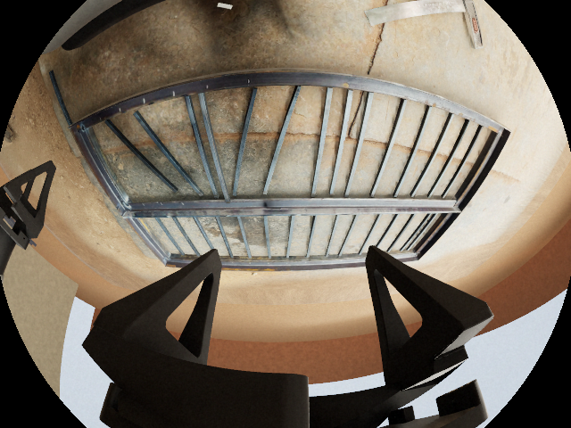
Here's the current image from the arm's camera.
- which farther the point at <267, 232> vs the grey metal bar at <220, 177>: the point at <267, 232>
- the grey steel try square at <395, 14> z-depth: 0.196 m
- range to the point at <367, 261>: 0.112 m
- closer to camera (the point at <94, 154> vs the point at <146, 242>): the point at <94, 154>
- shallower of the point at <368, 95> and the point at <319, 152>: the point at <368, 95>
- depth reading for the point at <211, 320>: 0.097 m
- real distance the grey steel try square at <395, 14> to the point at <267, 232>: 0.691 m
